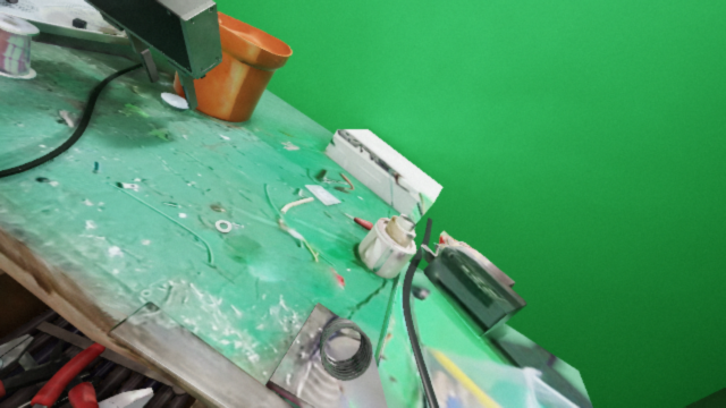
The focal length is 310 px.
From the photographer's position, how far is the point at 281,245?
0.37 meters

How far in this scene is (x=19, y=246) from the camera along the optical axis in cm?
22.8

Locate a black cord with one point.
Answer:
(38, 163)

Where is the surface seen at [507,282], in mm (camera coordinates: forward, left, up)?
(556, -256, -139)

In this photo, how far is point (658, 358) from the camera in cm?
92.2

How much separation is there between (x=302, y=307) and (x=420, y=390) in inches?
5.87

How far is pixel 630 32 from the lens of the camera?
62.3cm

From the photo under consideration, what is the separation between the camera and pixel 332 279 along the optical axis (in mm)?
378

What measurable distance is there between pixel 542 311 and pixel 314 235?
0.81 meters

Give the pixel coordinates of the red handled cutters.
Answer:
[96, 349]

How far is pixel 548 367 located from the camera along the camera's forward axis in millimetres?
502

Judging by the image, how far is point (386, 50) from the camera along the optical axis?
0.70m

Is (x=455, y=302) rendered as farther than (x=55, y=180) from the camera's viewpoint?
Yes

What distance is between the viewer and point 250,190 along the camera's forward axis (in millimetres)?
422

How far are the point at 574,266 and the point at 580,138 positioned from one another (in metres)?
0.35

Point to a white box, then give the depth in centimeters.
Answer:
[376,173], 63.8 centimeters

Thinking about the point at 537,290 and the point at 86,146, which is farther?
the point at 537,290

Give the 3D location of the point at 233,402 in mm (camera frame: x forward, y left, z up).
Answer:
(218, 90, -138)

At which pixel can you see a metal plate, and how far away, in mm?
[347, 362], 263 mm

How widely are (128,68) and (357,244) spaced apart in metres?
0.44

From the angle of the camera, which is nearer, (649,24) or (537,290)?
(649,24)
